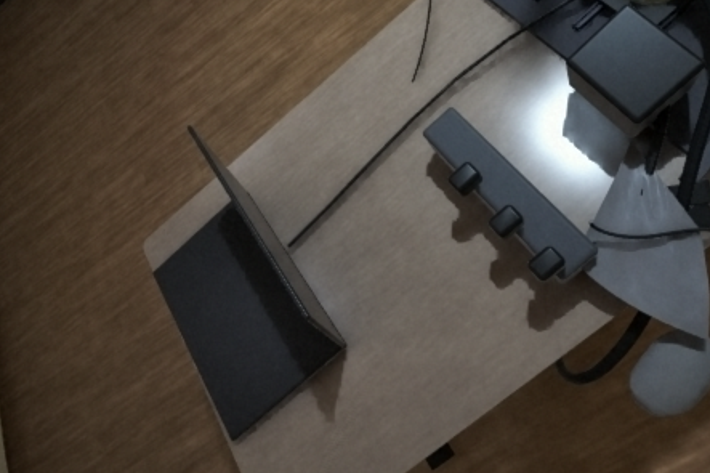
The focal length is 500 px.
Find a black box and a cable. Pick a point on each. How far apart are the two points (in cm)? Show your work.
Black box: at (637, 90), depth ~ 59.7 cm
Cable: at (659, 141), depth ~ 64.3 cm
Gap across the image ~ 8.1 cm
Depth gap = 64.3 - 59.7 = 4.6 cm
Total distance = sqrt(gap across the image**2 + depth gap**2) = sqrt(8.1**2 + 4.6**2) = 9.3 cm
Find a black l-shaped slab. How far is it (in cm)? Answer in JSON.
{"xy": [268, 329], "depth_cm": 80.8}
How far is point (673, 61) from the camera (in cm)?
58.3
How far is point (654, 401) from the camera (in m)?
0.611
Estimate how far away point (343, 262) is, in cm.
81.2
